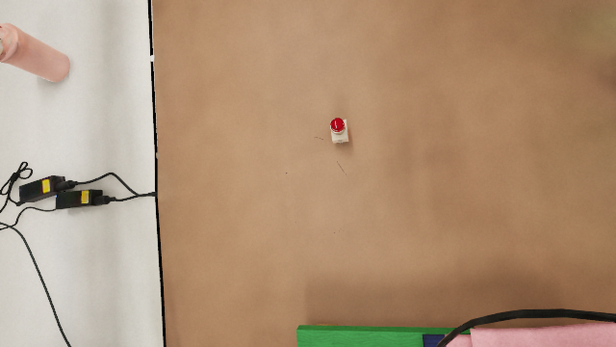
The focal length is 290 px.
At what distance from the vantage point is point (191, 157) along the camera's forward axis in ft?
2.105

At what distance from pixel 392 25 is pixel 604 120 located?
16.09 inches

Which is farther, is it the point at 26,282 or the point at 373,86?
the point at 26,282

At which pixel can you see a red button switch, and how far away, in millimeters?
(338, 133), 519 millimeters

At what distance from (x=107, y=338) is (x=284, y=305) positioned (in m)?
0.417

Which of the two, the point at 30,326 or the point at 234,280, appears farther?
the point at 30,326

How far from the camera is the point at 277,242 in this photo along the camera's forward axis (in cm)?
58.6

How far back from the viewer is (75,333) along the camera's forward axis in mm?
656

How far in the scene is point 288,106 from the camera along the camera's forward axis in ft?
2.003

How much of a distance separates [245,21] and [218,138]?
27.1 centimetres

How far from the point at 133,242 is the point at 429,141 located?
670 millimetres

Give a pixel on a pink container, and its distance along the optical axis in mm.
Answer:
(32, 54), 655 mm

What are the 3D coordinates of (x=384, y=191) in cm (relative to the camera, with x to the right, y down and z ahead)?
(14.7, 3.4, 55.5)

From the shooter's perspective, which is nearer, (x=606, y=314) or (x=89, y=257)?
(x=606, y=314)

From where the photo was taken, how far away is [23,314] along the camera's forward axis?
688 mm

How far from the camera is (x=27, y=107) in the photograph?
0.750 m

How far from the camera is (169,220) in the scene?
63.6cm

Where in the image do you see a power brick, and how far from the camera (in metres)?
[62, 200], 0.662 metres

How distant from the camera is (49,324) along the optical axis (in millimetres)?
671

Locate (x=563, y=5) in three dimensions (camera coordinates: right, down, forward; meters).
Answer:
(0.467, -0.307, 0.528)
